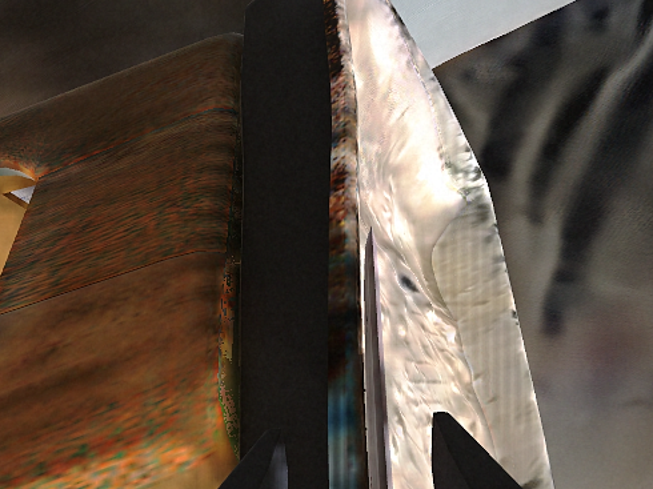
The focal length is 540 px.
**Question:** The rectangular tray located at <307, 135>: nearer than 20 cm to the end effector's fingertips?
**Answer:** Yep

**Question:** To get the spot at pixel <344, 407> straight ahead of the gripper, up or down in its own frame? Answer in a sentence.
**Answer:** In the tool frame, the vertical direction toward the spot at pixel <344, 407> is down.

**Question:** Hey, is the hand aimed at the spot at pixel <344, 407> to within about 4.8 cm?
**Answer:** Yep

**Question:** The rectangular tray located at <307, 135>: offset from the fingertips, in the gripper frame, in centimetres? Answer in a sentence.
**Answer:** You'd move 1.8 cm to the left, 3.2 cm up and 13.7 cm forward.

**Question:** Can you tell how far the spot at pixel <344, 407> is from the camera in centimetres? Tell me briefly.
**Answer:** Roughly 14.8 cm from the viewpoint.

